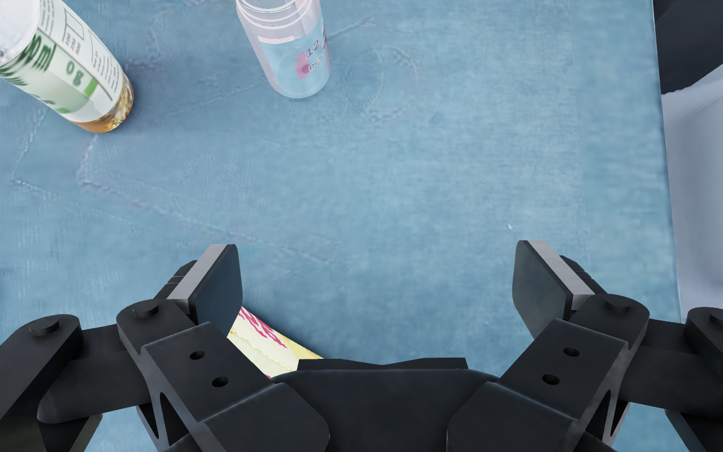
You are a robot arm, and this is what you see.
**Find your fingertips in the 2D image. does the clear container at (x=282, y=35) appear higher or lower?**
Higher

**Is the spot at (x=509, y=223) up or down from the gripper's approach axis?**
Down

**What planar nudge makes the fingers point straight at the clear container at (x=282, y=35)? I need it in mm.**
57 mm to the left, 74 mm up

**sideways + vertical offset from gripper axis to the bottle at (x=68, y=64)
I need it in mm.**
200 mm to the left, 57 mm up

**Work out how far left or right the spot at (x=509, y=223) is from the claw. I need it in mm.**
111 mm to the right

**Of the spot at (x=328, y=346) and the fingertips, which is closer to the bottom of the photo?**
The spot at (x=328, y=346)

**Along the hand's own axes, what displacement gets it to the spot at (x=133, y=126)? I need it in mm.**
199 mm to the left, 6 mm up, 261 mm forward

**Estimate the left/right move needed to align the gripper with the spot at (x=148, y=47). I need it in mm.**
192 mm to the left

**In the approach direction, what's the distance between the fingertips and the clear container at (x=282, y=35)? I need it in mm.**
Approx. 183 mm

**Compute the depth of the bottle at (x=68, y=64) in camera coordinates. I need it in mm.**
Approx. 312 mm

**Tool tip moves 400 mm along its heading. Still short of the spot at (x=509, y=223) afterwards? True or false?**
False

